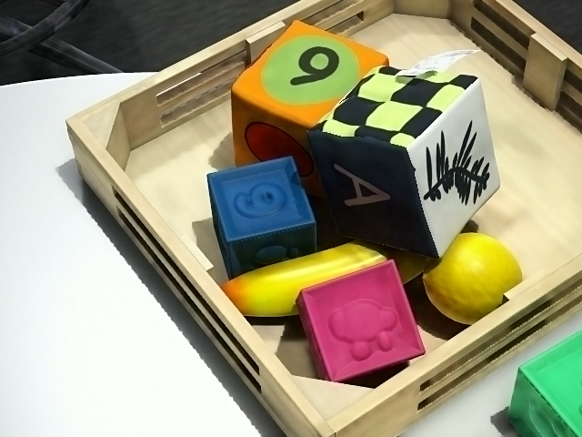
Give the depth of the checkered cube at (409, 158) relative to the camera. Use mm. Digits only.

629

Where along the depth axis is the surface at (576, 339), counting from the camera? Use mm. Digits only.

633

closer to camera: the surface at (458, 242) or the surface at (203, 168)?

surface at (458, 242)

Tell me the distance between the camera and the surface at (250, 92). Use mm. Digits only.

716

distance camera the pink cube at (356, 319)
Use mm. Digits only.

632

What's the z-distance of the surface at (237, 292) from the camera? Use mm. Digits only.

690

